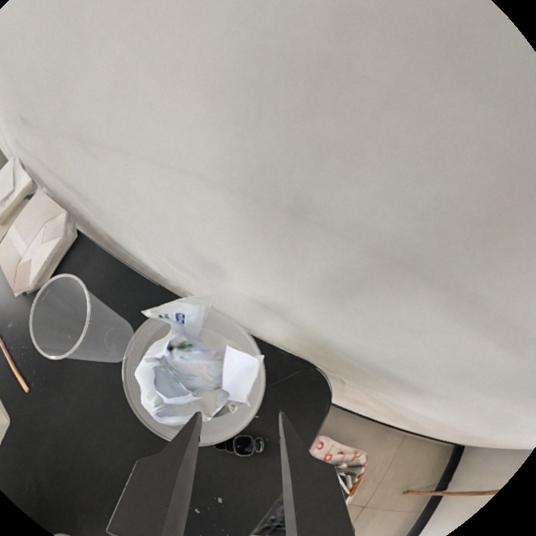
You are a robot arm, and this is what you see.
Prompt: Point the gripper at the folded white paper bag seen at (26, 267): going by the camera picture, up or down?
Response: up

Prompt: sideways move needed to align with the surface at (128, 467) in m? Leave out the unit. Positive means right.
Response: -0.141

Prompt: In this image, how far are the gripper's fingertips from the empty clear plastic cup in m? Leave out the unit.
Response: 0.164

Prompt: Is the gripper more to the left than the folded white paper bag seen at (26, 267) is?
Response: No

